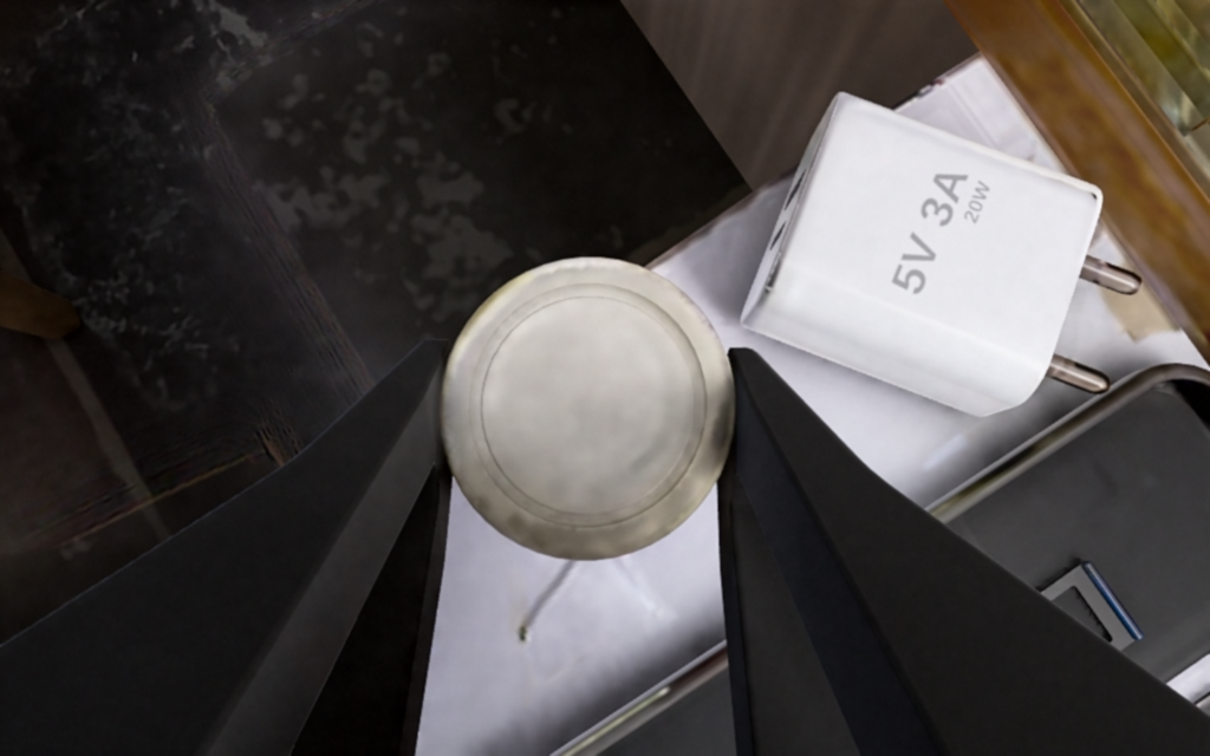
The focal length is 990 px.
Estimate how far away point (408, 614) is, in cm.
10.1
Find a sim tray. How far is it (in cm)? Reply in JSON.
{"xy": [1120, 631], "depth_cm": 17.4}
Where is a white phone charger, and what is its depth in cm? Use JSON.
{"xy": [853, 243], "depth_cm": 15.9}
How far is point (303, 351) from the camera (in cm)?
92.0
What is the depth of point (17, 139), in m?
0.949
